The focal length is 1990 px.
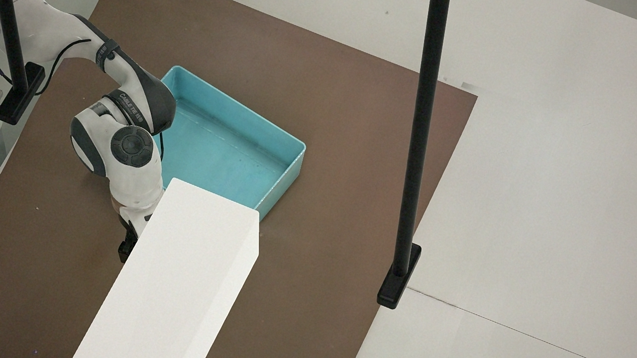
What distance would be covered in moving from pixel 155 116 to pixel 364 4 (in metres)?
0.958

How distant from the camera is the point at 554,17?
4108 mm

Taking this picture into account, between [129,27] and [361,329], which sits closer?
[361,329]

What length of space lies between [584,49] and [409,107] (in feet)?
1.284

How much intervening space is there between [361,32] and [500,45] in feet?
0.941

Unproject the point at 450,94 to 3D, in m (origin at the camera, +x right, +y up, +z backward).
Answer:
(0.267, 0.171, -4.005)

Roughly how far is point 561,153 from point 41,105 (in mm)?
1041

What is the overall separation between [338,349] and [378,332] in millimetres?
87

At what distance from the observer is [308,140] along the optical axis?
12.927 ft

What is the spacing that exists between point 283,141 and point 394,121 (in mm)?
252

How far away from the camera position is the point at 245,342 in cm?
371.8

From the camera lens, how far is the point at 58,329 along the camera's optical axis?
371.9 cm

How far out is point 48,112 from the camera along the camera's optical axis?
395.4 cm

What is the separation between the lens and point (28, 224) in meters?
3.827

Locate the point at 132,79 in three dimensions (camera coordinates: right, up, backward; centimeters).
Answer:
(-30.8, 16.5, -328.0)

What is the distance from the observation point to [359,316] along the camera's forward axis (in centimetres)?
374.5

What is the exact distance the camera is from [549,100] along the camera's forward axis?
4006 millimetres

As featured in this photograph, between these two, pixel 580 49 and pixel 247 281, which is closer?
pixel 247 281

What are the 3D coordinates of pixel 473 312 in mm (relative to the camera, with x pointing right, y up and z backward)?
(294, -252, -3766)

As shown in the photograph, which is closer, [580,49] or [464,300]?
[464,300]

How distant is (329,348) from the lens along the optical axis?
371.2 centimetres
